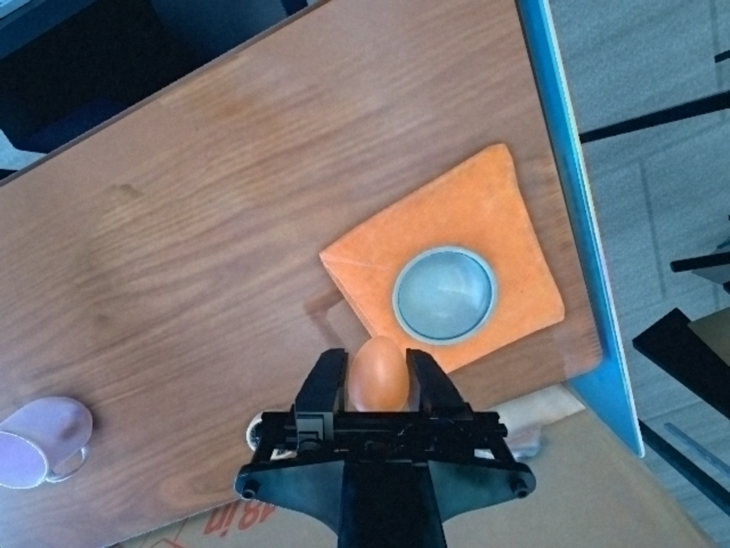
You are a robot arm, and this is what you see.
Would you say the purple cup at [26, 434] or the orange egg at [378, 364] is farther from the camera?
purple cup
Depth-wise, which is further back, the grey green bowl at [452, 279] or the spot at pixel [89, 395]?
spot at pixel [89, 395]
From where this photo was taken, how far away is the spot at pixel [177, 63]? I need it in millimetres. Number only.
619
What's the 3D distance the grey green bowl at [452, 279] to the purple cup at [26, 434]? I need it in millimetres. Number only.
339
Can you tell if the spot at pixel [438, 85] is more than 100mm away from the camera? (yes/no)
yes
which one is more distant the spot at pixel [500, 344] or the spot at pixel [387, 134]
spot at pixel [500, 344]
